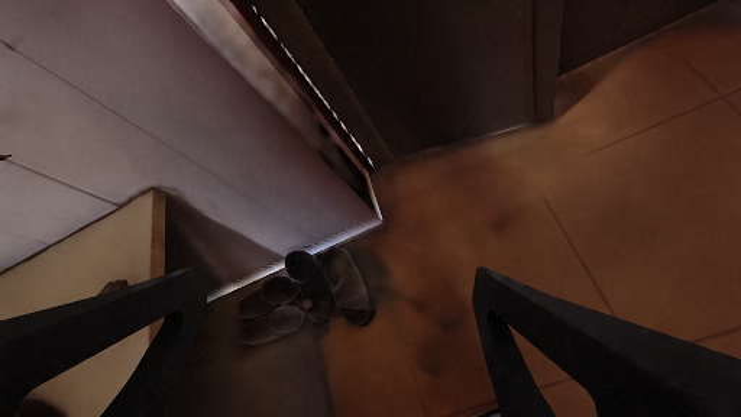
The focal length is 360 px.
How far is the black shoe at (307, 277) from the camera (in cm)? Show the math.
True size ≈ 22.6 cm
Edges: (294, 250), (328, 316)
Size in pixels = √((328 - 294)² + (316 - 250)²) = 74 px
Depth = focal length · true size / size in pixels = 360 · 22.6 / 74 = 109.9 cm
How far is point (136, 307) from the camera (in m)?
0.086
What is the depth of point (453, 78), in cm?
91.8
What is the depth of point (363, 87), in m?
0.924
